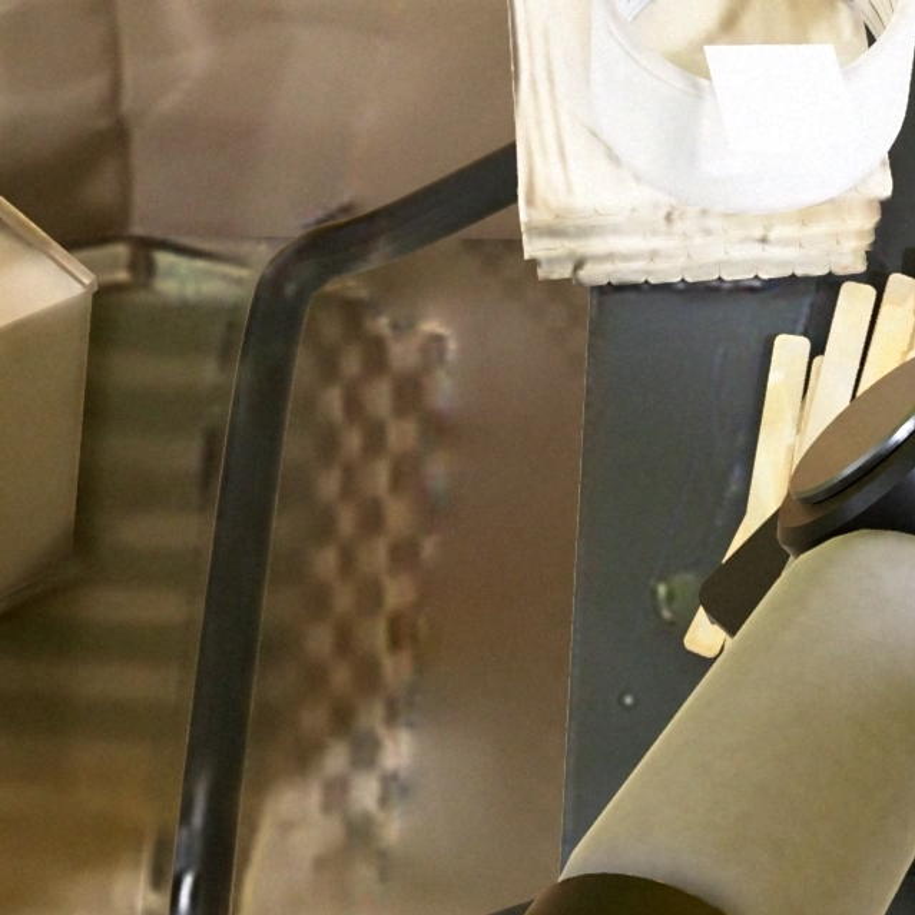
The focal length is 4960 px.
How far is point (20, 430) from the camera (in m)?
1.653
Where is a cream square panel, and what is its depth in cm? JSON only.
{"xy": [590, 241], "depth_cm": 152.1}
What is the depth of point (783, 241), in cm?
153.1
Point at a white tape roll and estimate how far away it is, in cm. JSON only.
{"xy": [715, 131], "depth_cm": 147.7}
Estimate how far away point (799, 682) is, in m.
1.016
